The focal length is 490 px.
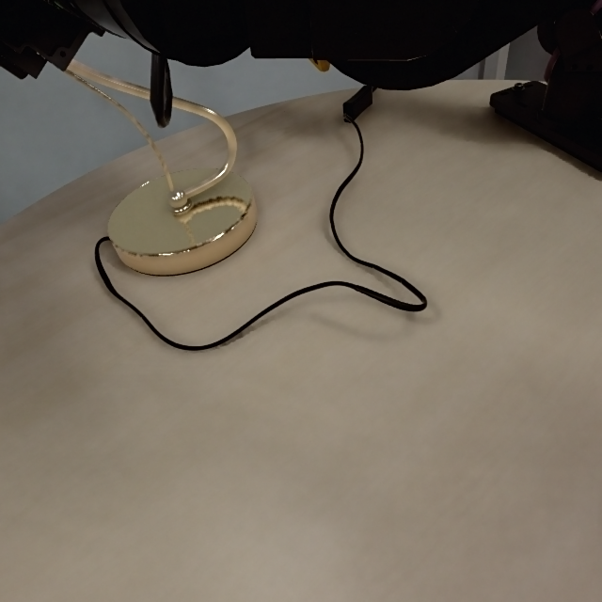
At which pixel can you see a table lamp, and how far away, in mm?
[183, 213], 485 mm

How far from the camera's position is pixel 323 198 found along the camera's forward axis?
0.520 meters

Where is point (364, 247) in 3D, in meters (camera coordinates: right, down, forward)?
(0.059, -0.050, 0.453)

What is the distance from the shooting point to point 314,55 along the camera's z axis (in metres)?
0.116

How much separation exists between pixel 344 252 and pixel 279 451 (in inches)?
7.81

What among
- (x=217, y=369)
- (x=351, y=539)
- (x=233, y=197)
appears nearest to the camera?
(x=351, y=539)

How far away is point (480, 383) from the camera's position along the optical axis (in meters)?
0.336

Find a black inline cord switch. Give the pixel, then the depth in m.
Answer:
[355,103], 0.618 m

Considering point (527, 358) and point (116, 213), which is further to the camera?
point (116, 213)

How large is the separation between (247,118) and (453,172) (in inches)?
12.33

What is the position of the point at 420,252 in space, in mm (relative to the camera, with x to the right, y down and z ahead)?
(108, -44, 438)

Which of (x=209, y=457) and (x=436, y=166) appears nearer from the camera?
(x=209, y=457)

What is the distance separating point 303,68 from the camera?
1.169m

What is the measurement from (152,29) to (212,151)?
51.4 cm

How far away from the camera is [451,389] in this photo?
33.5 cm

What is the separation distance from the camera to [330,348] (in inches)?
14.78

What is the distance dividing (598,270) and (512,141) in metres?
0.218

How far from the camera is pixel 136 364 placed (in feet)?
1.285

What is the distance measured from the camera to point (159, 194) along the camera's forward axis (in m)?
0.519
